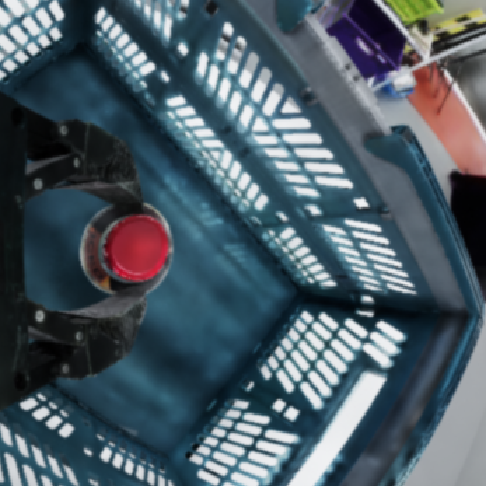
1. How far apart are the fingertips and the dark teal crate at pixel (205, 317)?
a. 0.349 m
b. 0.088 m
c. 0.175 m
c.
